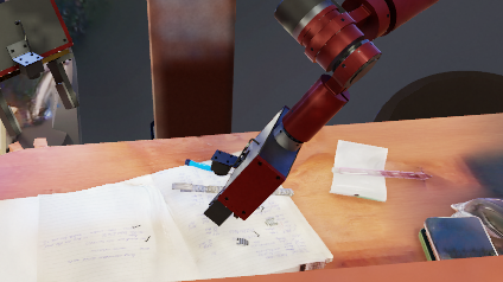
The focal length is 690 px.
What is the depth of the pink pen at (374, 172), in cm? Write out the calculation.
Real span ≈ 14.9 cm
Edge pixels: (332, 169), (432, 177)
Span in pixels = √((432 − 332)² + (177 − 169)²) = 100 px
Depth = focal length × real span ÷ span in pixels = 690 × 14.9 ÷ 100 = 102.8 cm
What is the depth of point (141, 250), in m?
0.926
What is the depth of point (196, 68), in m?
1.234
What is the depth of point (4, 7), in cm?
87.1
